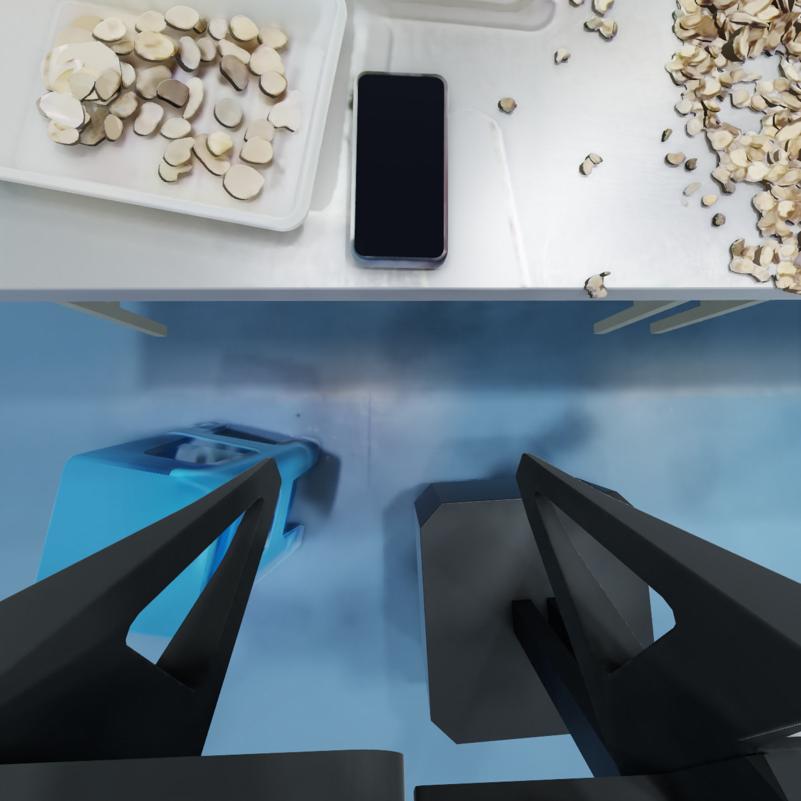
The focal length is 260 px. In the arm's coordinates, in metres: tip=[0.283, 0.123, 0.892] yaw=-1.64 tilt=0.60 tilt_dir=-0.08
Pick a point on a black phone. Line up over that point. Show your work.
Black phone: at (416, 221)
Spot straight below the gripper: (394, 420)
Error right in the picture ~ 0.019 m
Error up in the picture ~ 0.178 m
Picture right, in the arm's axes = (cos(yaw), sin(yaw)) = (cos(-1.64), sin(-1.64)) = (-0.069, -0.998)
Picture up, in the arm's axes = (-sin(yaw), cos(yaw)) = (0.998, -0.069)
Move = error right * picture right + error up * picture up = 0.019 * (-0.069, -0.998) + 0.178 * (0.998, -0.069) = (0.176, -0.031) m
New position = tip + move = (0.283, 0.123) + (0.176, -0.031) = (0.459, 0.092) m
Distance to move = sqrt(0.176**2 + (-0.031)**2) = 0.179 m
Lined up before moving (within 0.02 m)? 0.179 >= 0.02, so no
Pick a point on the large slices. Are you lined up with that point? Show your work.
Large slices: at (78, 64)
Spot straight below the gripper: (394, 420)
Error right in the picture ~ -0.250 m
Error up in the picture ~ 0.305 m
Picture right, in the arm's axes = (cos(yaw), sin(yaw)) = (cos(-1.64), sin(-1.64)) = (-0.069, -0.998)
Picture up, in the arm's axes = (-sin(yaw), cos(yaw)) = (0.998, -0.069)
Move = error right * picture right + error up * picture up = -0.250 * (-0.069, -0.998) + 0.305 * (0.998, -0.069) = (0.322, 0.228) m
New position = tip + move = (0.283, 0.123) + (0.322, 0.228) = (0.605, 0.351) m
Distance to move = sqrt(0.322**2 + 0.228**2) = 0.395 m
Lined up (within 0.02 m)? 0.395 >= 0.02, so no
